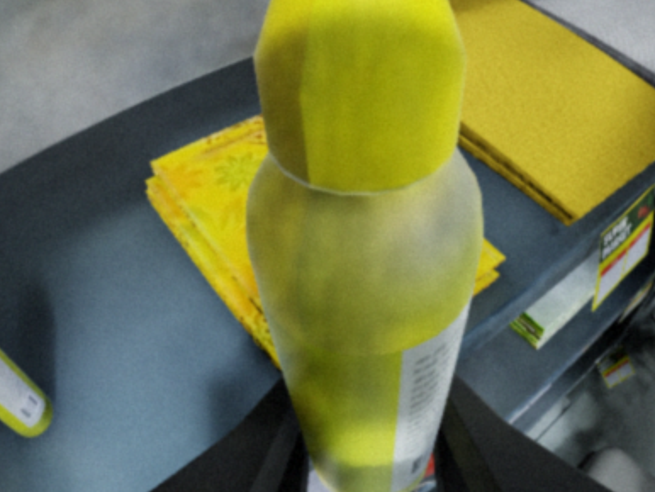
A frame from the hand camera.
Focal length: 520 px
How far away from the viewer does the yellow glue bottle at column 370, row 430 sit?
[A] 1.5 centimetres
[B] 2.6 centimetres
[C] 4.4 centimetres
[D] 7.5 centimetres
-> D
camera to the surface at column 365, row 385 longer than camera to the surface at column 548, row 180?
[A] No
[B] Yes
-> A
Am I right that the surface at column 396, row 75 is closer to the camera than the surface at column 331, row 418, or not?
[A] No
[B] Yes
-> B
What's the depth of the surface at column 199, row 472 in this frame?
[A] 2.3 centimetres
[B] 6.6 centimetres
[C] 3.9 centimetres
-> B
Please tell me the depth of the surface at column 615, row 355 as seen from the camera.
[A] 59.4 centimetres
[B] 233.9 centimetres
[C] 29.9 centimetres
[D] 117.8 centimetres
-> D
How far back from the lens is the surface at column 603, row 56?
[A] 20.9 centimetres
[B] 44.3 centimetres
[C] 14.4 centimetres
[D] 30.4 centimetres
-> B
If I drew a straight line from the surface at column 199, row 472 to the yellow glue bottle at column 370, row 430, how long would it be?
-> 2.6 centimetres
